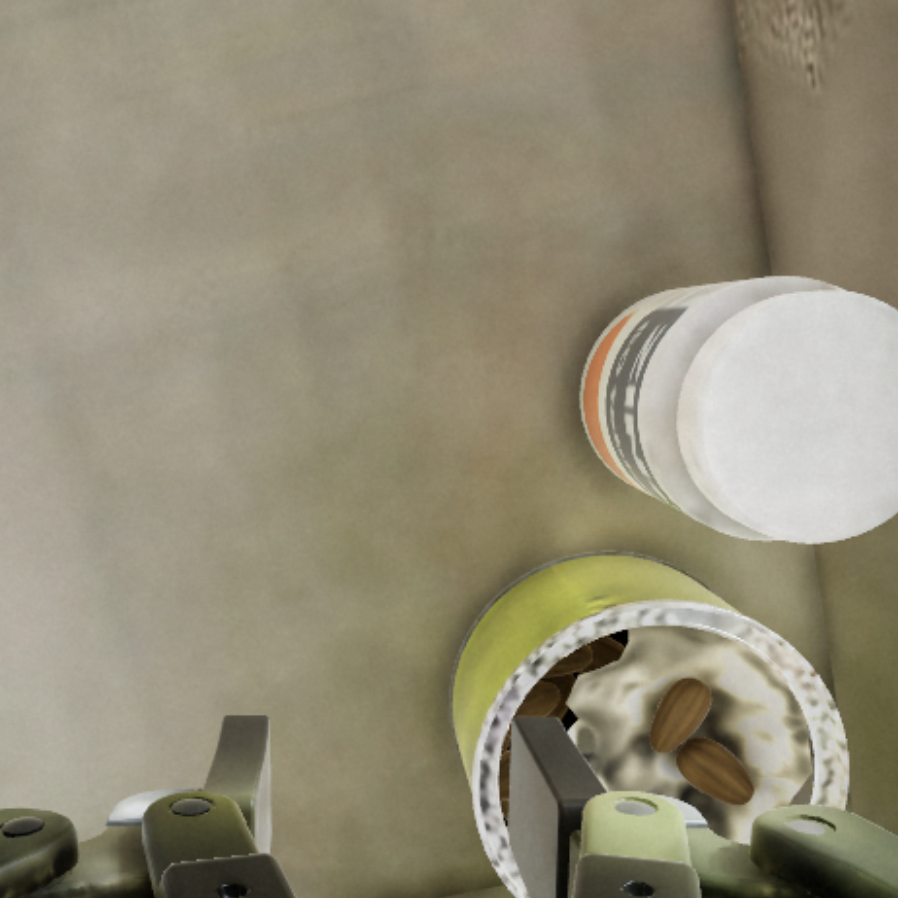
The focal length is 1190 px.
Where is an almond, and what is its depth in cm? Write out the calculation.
Position in the image: (665, 731)
Edge pixels: (655, 750), (701, 681)
Size in pixels = √((701 − 655)² + (750 − 681)²) = 83 px
Actual size ≈ 2.0 cm
Distance from the camera = focal length × actual size ÷ size in pixels = 1190 × 2.0 ÷ 83 = 28.7 cm
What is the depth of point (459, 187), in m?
0.302
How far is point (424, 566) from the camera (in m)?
0.321
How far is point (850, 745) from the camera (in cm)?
32.3
